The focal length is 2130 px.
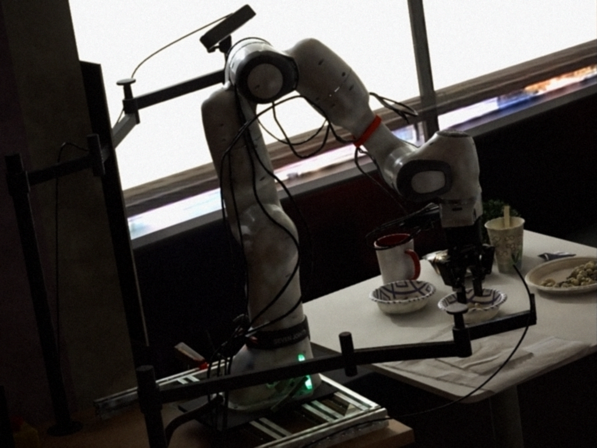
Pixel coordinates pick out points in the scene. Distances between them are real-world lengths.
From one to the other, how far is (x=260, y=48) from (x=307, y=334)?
0.599m

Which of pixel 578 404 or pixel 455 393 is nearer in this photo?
pixel 455 393

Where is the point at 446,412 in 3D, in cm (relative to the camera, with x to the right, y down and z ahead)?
(36.8, 46.7, 528.9)

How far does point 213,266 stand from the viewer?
210.63 inches

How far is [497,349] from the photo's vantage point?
443.4 cm

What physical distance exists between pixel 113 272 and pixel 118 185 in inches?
8.36

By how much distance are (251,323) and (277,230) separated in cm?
19.1

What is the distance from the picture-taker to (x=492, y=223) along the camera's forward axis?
491.0 cm

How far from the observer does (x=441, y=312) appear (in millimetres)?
4708

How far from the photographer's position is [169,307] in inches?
207.56

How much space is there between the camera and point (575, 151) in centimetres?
598.3

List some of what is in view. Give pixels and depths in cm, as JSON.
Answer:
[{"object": "paper cup", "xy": [504, 257], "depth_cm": 486.9}, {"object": "patterned bowl", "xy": [392, 301], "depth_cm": 470.6}]

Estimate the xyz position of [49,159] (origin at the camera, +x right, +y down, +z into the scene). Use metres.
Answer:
(-0.512, -0.132, 4.382)

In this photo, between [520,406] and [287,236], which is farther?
[520,406]

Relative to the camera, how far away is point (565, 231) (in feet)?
19.429

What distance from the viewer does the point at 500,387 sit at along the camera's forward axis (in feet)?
13.893

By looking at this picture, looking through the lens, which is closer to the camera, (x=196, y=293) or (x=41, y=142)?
(x=41, y=142)

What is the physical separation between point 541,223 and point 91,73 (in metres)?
1.904
